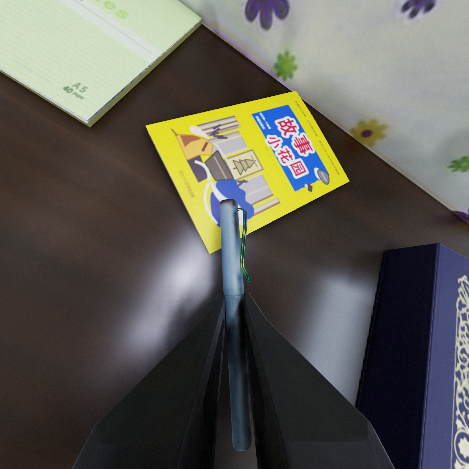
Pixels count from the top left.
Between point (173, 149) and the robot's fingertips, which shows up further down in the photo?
The robot's fingertips.

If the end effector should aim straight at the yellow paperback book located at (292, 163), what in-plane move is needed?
69 millimetres right, 83 millimetres up.

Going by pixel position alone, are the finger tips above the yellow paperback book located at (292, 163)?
No.

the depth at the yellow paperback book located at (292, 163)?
193 millimetres.

